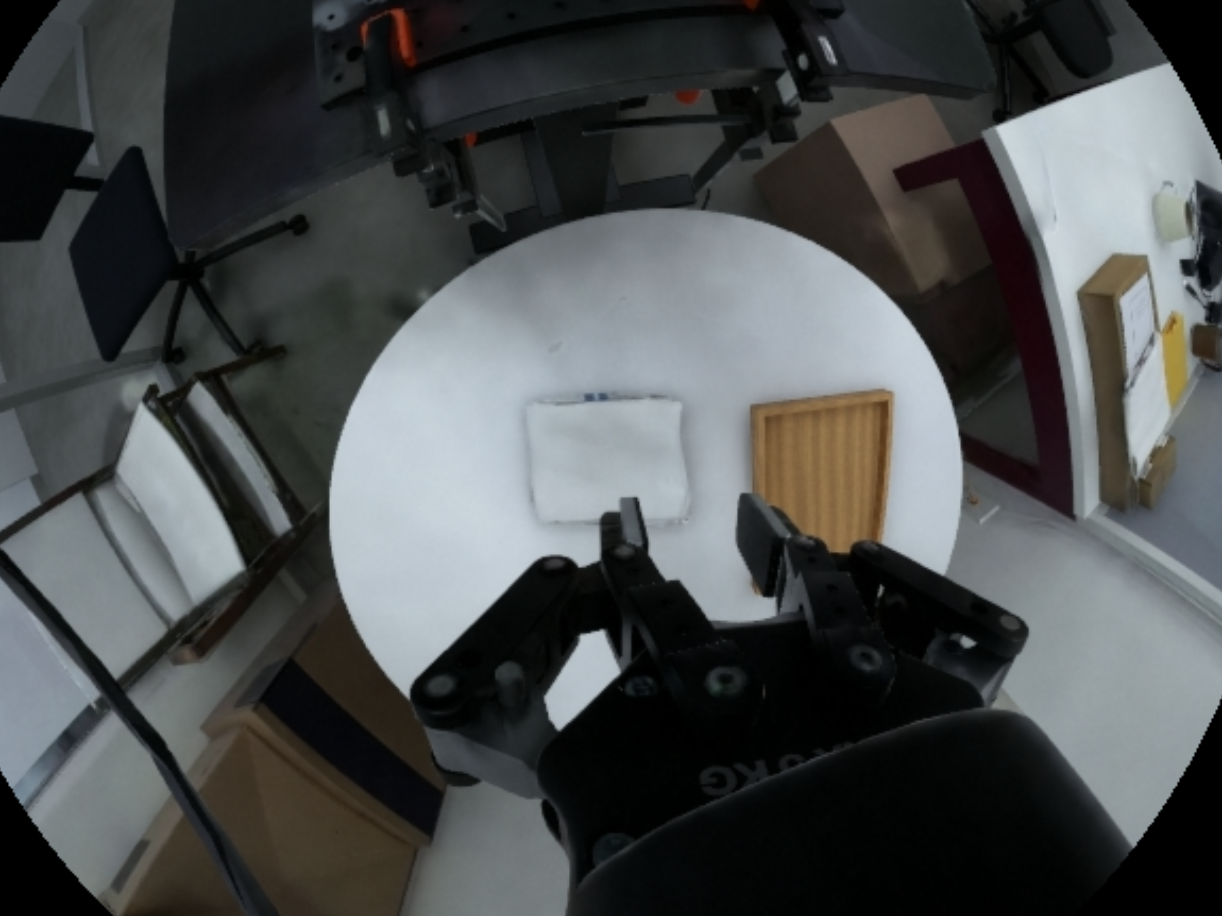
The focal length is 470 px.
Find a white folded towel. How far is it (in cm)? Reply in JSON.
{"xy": [562, 434], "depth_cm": 49.5}
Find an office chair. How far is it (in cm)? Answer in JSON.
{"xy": [124, 264], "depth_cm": 69.5}
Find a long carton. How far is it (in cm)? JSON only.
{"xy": [1104, 283], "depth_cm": 39.5}
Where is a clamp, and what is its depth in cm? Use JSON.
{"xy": [785, 7], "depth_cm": 15.1}
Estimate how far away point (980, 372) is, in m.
1.235
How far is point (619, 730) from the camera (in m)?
0.064
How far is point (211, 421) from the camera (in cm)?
82.5
